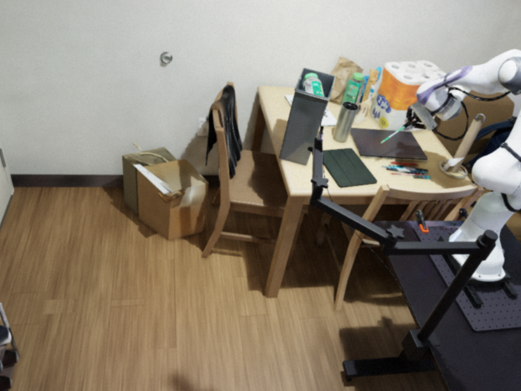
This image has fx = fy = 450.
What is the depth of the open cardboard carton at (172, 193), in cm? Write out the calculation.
Real size ≈ 43.8 cm
Opposite edges: (169, 161), (177, 238)
Apparent size = √((177 − 169)² + (238 − 161)²) = 77 px
Distance from the camera = focal length × real size / apparent size = 450 × 43.8 / 77 = 256.0 cm
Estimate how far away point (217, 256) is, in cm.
250.5
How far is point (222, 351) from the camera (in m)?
2.081
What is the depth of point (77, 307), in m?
2.140
